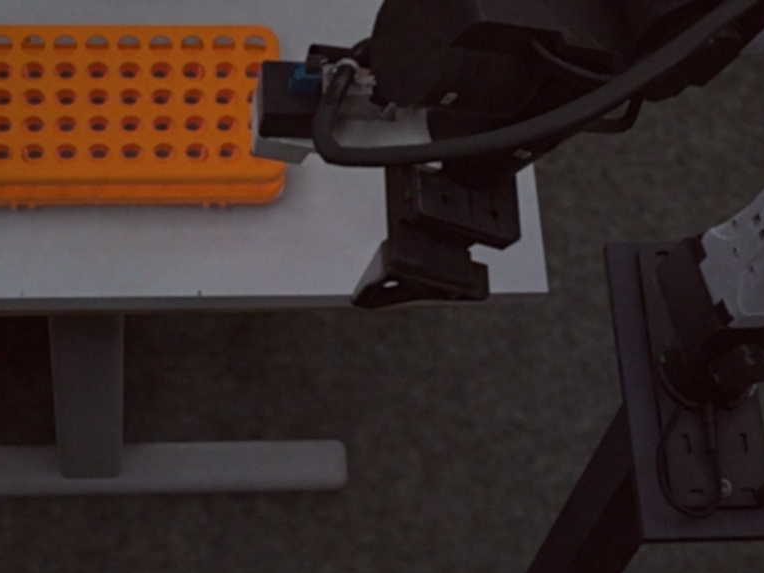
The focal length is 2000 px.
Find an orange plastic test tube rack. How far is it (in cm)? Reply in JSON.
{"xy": [54, 180], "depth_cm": 137.3}
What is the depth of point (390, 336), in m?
2.050
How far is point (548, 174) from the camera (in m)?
2.155
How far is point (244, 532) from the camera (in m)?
1.942
